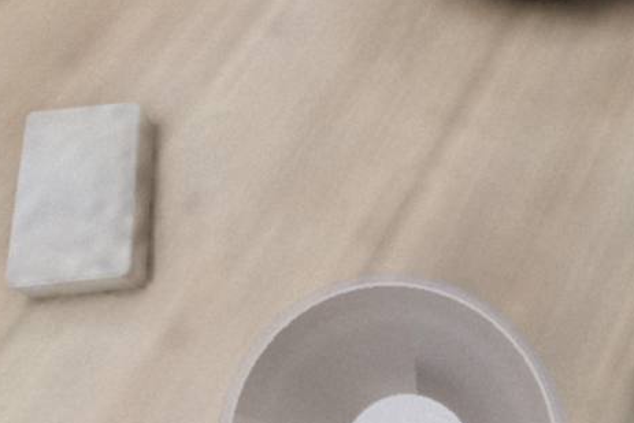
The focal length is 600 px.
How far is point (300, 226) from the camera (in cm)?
33.1
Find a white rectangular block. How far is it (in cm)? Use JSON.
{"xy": [107, 156], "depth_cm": 33.8}
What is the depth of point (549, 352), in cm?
28.8
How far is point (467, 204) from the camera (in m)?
0.32
